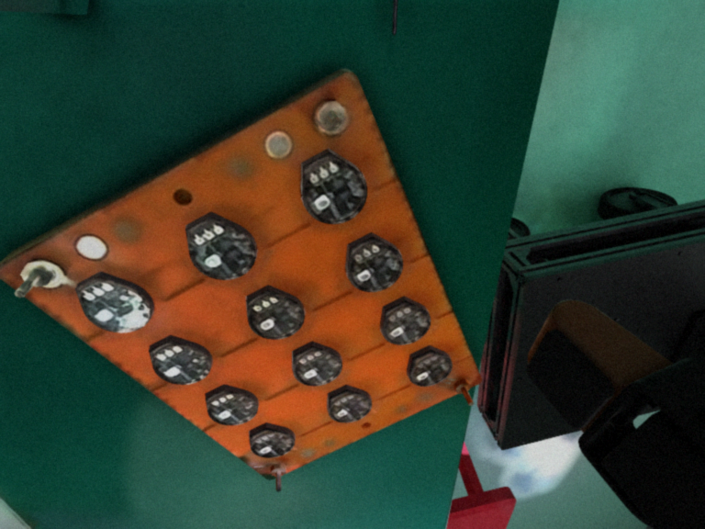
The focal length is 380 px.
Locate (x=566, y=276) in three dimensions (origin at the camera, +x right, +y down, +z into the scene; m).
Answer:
(0.382, 0.022, 0.685)

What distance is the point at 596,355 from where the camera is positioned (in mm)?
100

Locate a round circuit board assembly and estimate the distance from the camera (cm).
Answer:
(353,403), 21.7 cm

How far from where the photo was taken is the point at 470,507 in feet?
3.051

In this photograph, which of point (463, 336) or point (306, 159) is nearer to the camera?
point (306, 159)

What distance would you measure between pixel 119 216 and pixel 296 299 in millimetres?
76

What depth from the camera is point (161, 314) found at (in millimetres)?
166

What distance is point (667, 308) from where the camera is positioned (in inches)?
30.87

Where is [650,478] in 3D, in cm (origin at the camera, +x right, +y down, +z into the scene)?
(7.1, 5.1, 9.1)

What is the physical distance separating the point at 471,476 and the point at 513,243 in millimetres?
845

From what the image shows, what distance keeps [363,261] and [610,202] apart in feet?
3.616

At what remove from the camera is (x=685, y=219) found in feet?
2.638

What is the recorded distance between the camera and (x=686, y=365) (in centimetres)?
9.2

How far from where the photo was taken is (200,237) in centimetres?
14.8

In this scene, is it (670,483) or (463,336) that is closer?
(670,483)

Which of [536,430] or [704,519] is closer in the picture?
[704,519]

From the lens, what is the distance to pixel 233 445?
22.1 cm

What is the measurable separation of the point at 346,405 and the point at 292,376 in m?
0.039
